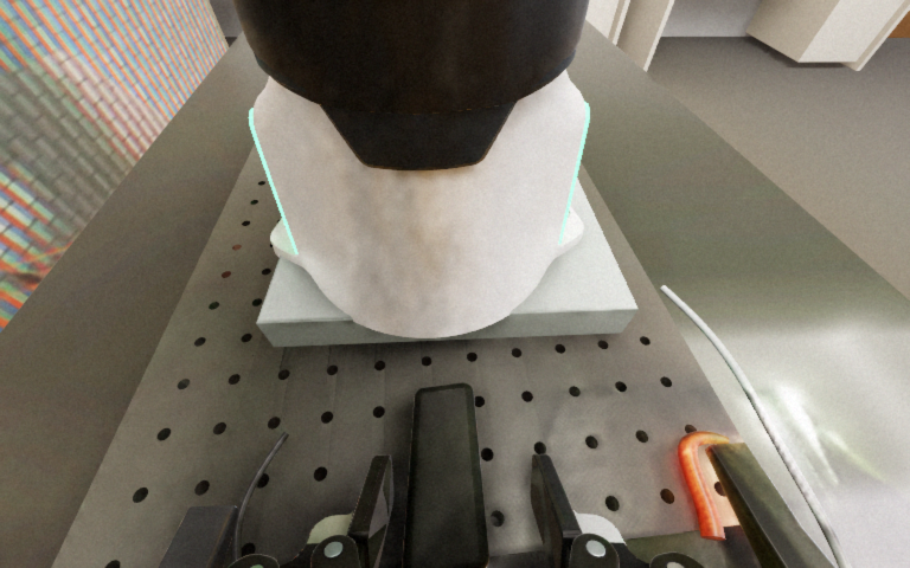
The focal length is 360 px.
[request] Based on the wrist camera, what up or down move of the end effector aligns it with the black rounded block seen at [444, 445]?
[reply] up: 0.2 inches
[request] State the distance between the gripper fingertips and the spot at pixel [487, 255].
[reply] 3.5 inches
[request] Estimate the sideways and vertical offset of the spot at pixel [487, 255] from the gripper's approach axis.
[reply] right: 0.5 inches and up: 3.3 inches
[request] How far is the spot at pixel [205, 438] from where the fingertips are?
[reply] 4.8 inches
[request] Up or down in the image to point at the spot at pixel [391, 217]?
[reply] up
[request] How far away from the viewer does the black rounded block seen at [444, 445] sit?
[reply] 5.9 inches
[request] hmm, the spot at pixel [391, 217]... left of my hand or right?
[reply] left
